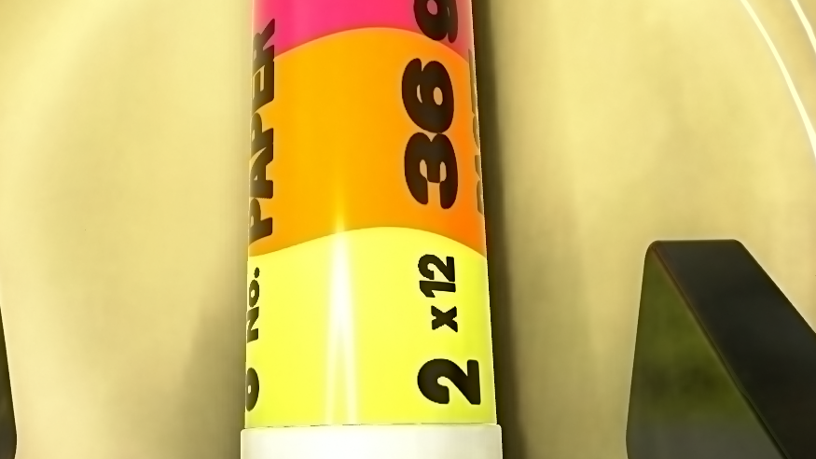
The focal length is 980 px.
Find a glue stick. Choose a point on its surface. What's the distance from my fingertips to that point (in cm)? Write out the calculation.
Where the fingertips would meet: pixel (324, 325), depth ≈ 8.6 cm
Glue stick: pixel (344, 134), depth ≈ 11.0 cm
Ahead = object depth - fingertip depth = 11.0 - 8.6 = 2.4 cm
Right of the fingertips ≈ 0.1 cm
Down from the fingertips ≈ -1.6 cm
Total distance = sqrt(ahead^2 + right^2 + down^2) = sqrt(2.4^2 + 0.1^2 + (-1.6)^2) = 2.9 cm
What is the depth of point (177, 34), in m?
0.146
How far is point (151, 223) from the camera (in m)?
0.138
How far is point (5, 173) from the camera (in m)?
0.140
